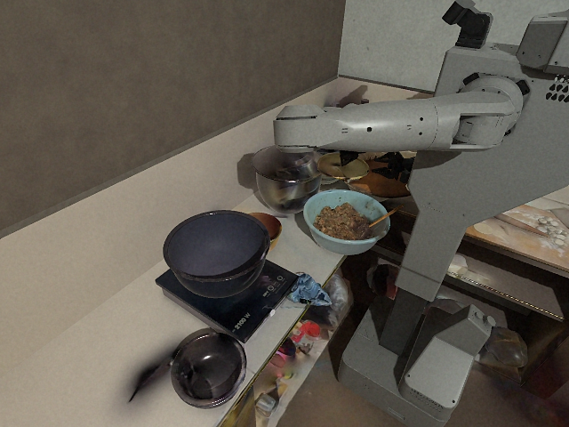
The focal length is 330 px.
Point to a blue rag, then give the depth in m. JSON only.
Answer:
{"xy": [299, 292], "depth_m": 1.126}

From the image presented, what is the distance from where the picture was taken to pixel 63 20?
74.7cm

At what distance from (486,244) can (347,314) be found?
94.6 cm

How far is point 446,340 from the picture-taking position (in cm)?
138.9

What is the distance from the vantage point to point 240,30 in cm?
120.9

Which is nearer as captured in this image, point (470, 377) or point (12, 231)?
point (12, 231)

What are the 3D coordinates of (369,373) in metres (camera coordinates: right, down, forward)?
(0.393, 0.738, 1.515)

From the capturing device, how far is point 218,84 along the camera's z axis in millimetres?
1212

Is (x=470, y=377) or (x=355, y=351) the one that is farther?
(x=470, y=377)

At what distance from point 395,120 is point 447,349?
1.132 meters

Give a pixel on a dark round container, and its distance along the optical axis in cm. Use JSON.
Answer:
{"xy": [203, 371], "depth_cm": 92.9}

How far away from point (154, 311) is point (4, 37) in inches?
32.16

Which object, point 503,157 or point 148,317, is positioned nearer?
point 503,157

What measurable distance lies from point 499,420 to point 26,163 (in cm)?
217.1

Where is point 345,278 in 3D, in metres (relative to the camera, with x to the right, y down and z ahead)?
(0.424, 0.455, 2.279)

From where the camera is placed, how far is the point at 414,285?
4.239 feet

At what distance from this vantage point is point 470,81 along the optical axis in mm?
851

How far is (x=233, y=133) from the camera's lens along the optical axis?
1367mm

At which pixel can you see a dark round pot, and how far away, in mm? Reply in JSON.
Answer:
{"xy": [203, 265], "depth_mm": 1139}

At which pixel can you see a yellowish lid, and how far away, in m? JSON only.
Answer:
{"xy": [330, 164], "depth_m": 1.314}

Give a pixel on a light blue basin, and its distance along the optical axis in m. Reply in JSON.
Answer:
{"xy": [328, 197], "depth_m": 1.475}

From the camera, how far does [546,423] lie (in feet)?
5.215
